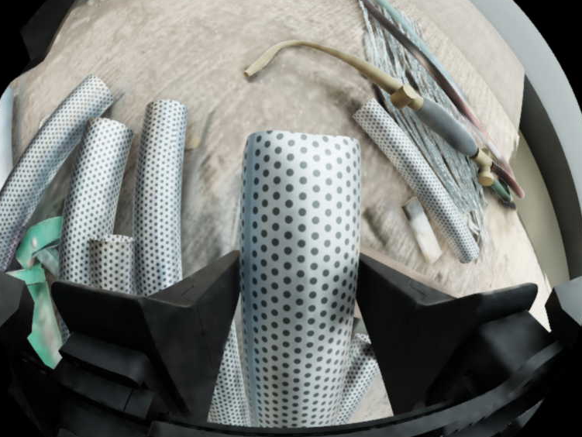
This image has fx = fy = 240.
The camera is separated from the silver perforated metal tube at (x=297, y=255) by 0.079 metres.
The camera is separated from the welding torch at (x=442, y=119) by 0.238 metres.
The camera is separated from point (x=290, y=147) by 0.078 metres.
The camera is separated from point (x=256, y=400) by 0.091 metres.
The camera is separated from point (x=111, y=128) by 0.158 metres.
The camera is separated from point (x=435, y=283) by 0.219 metres.
